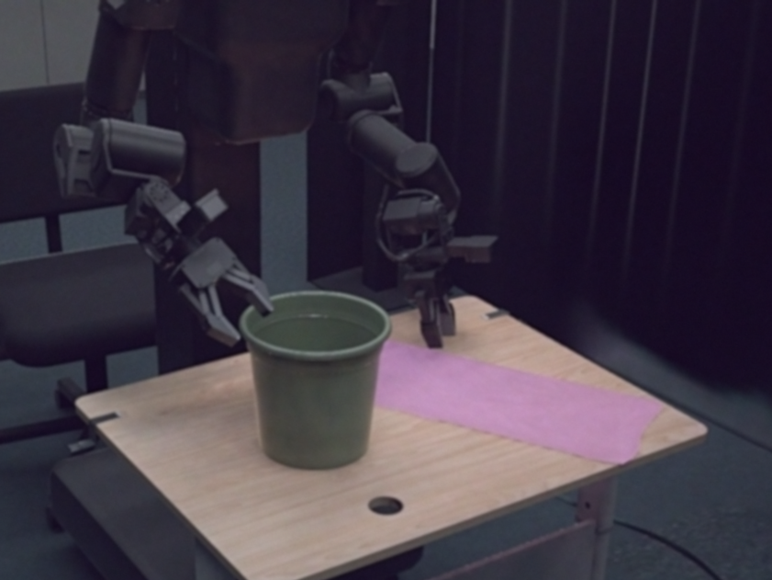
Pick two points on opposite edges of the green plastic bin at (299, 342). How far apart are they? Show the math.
True size ≈ 27.4 cm
Edge pixels: (315, 291), (315, 470)
Apparent size = 470 - 291 = 179 px
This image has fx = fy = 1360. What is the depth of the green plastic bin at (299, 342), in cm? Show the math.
Distance = focal length × true size / apparent size = 1360 × 27.4 / 179 = 208.2 cm
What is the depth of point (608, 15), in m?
3.366
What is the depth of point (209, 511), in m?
1.871
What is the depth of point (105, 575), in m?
2.601
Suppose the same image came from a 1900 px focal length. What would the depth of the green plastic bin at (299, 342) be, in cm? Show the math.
Distance = focal length × true size / apparent size = 1900 × 27.4 / 179 = 290.8 cm
